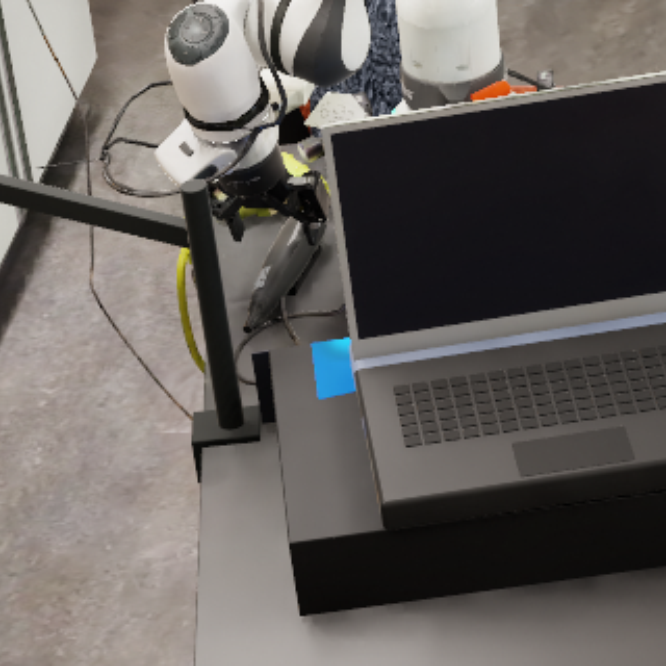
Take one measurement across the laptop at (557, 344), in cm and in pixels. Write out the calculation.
Actual size ≈ 40.4 cm
Endpoints: (518, 93), (582, 501)
Size in pixels = √((582 - 518)² + (501 - 93)²) = 413 px
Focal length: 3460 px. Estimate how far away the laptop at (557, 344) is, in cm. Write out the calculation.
Depth = focal length × actual size / size in pixels = 3460 × 40.4 / 413 = 338.5 cm
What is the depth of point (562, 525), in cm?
328.0
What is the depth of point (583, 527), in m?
3.283
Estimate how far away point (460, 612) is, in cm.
329.6
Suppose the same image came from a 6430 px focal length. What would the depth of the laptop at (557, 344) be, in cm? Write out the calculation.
Depth = focal length × actual size / size in pixels = 6430 × 40.4 / 413 = 629.0 cm
